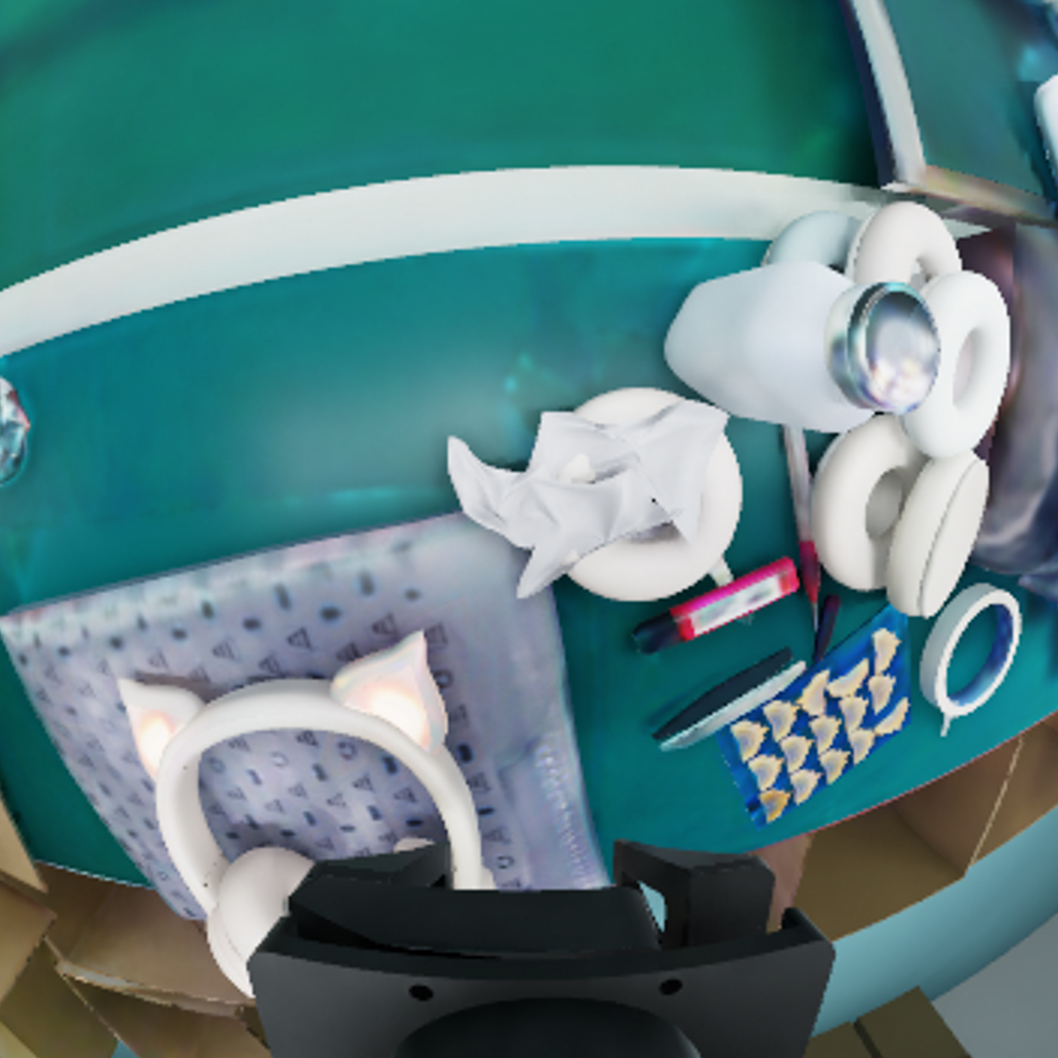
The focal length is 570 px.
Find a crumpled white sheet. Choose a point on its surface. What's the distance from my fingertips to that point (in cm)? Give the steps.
Where the fingertips would meet: at (532, 858), depth ≈ 16.0 cm
Crumpled white sheet: at (677, 470), depth ≈ 23.1 cm
Ahead = object depth − fingertip depth = 23.1 − 16.0 = 7.1 cm
Right of the fingertips ≈ 6.2 cm
Down from the fingertips ≈ -13.1 cm
Distance = √(ahead² + right² + down²) = √(7.1² + 6.2² + (-13.1)²) = 16.1 cm
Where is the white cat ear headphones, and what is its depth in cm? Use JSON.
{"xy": [241, 894], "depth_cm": 19.8}
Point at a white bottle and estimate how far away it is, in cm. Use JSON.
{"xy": [728, 338], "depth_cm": 19.0}
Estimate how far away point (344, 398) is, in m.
0.24
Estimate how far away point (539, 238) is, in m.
0.24
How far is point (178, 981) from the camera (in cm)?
43.2
